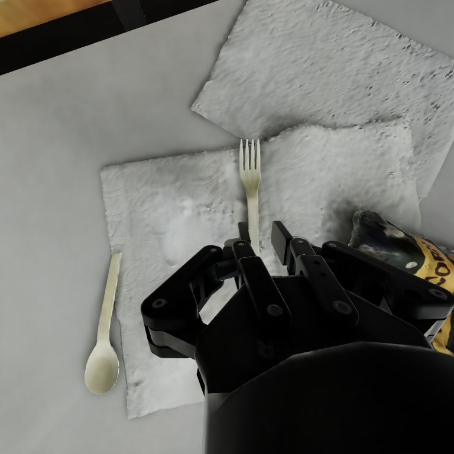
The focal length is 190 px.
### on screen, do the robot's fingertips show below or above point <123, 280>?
Above

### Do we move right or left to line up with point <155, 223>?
left

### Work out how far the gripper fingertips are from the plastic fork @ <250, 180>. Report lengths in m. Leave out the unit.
0.070

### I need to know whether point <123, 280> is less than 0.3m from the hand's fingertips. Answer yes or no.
Yes

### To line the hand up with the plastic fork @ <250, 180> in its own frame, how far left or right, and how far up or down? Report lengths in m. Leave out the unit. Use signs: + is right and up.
[0.001, 0.034]

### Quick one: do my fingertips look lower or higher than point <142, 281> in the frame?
Higher

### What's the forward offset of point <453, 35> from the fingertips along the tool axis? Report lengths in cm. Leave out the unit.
13.5

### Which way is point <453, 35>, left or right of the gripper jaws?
right

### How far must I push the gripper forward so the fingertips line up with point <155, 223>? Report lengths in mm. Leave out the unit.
46

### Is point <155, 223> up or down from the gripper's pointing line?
down

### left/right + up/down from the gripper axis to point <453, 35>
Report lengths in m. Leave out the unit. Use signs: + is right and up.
[0.240, 0.186]

